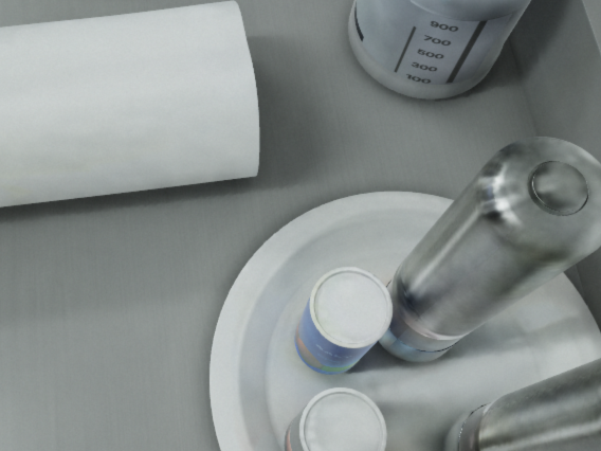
How far is the spray bottle at (x=425, y=24) from me, looking through this camera?
=> 48cm
Q: distance between the tall silver cylinder at (x=510, y=239) and the blue shaker at (x=340, y=306)?
=> 13cm
Give the depth of the blue shaker at (x=340, y=306) relative to the camera.
=> 42cm
distance from camera to the tall silver cylinder at (x=510, y=239)?
=> 31cm
Point (x=196, y=270) is how far from the camera?
=> 51cm
Can you tell if point (x=147, y=90) is more than 30cm away from the camera?
=> Yep
